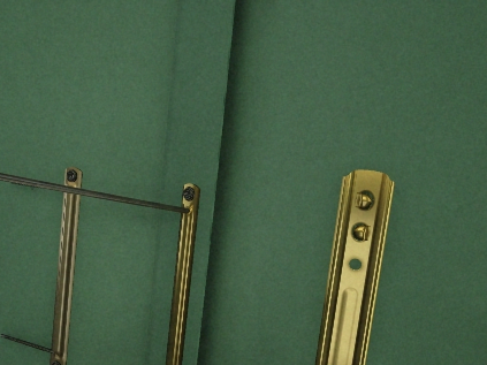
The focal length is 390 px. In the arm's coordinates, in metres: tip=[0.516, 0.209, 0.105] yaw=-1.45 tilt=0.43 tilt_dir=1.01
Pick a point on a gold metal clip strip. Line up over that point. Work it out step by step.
Gold metal clip strip: pixel (343, 352)
Going straight down, the gripper lands at: (284, 239)
Error right in the image ≈ 0.022 m
Error up in the image ≈ -0.041 m
Image right, in the arm's axes = (cos(yaw), sin(yaw)) = (cos(-1.45), sin(-1.45)) = (0.121, -0.993)
Image up, in the arm's axes = (-sin(yaw), cos(yaw)) = (0.993, 0.121)
Move = error right × image right + error up × image up = 0.022 × (0.121, -0.993) + (-0.041) × (0.993, 0.121) = (-0.038, -0.027) m
Target = tip + move = (0.516, 0.209) + (-0.038, -0.027) = (0.478, 0.182) m
Distance to move = √((-0.038)² + (-0.027)²) = 0.047 m
Lined up before the move (within 0.02 m)? 0.047 ≥ 0.02, so no
